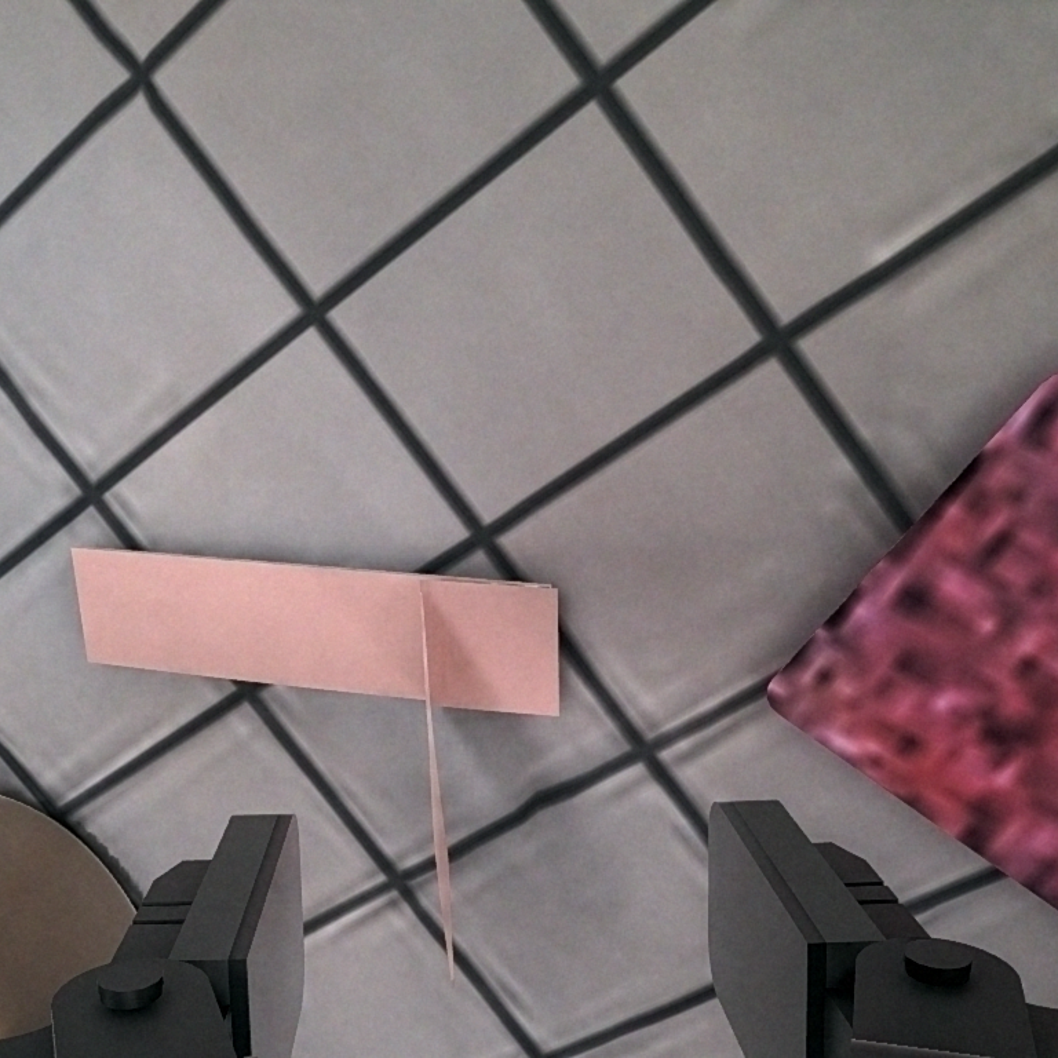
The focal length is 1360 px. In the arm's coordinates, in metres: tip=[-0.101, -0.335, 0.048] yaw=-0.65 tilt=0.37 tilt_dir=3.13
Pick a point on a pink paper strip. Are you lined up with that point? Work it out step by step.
Pink paper strip: pixel (336, 623)
Going straight down, the gripper lands at: (593, 696)
Offset right in the picture ≈ -0.037 m
Offset up in the picture ≈ 0.009 m
Picture right, in the arm's axes = (cos(yaw), sin(yaw)) = (cos(-0.65), sin(-0.65)) = (0.796, -0.605)
Picture up, in the arm's axes = (-sin(yaw), cos(yaw)) = (0.605, 0.796)
Move = offset right × picture right + offset up × picture up = -0.037 × (0.796, -0.605) + 0.009 × (0.605, 0.796) = (-0.024, 0.030) m
New position = tip + move = (-0.101, -0.335) + (-0.024, 0.030) = (-0.125, -0.305) m
Distance to move = √((-0.024)² + 0.030²) = 0.038 m
Lined up (within 0.02 m)? 0.038 ≥ 0.02, so no
